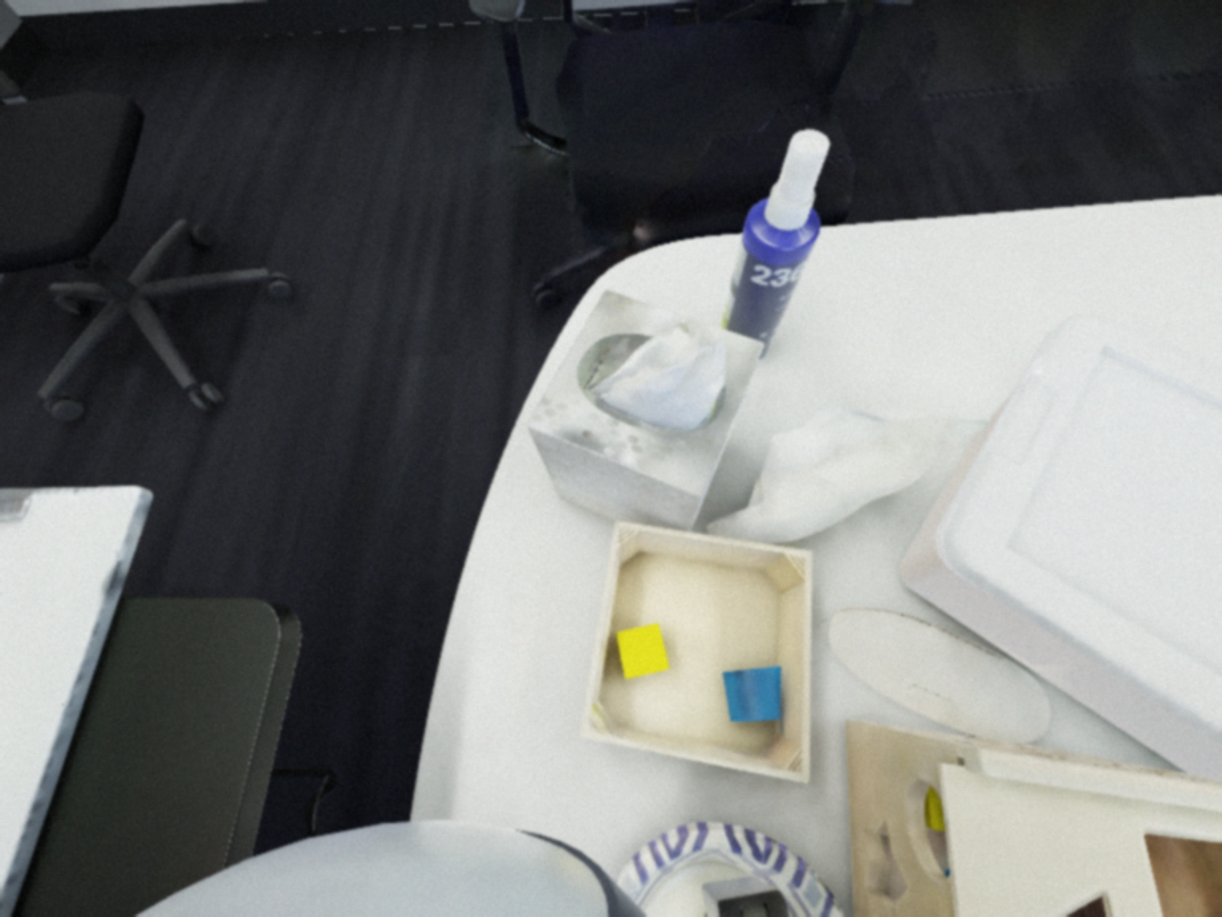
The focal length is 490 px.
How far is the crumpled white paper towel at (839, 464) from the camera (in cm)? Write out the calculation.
Real size ≈ 6.8 cm
Endpoints: (812, 417), (863, 504)
Size in the image = sqrt((863 - 812)^2 + (504 - 417)^2) = 101 px
Depth = focal length * real size / size in the image = 490 * 6.8 / 101 = 33.0 cm
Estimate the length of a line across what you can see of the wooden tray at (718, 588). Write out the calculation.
Real size ≈ 13.2 cm
Endpoints: (693, 760), (730, 538)
Size in the image = sqrt((730 - 693)^2 + (760 - 538)^2) = 225 px
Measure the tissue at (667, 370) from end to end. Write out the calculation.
Real size ≈ 6.0 cm
Endpoints: (636, 420), (695, 327)
Size in the image = sqrt((695 - 636)^2 + (420 - 327)^2) = 110 px
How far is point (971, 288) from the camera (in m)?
0.477
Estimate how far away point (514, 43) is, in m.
0.763
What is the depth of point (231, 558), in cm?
117.9
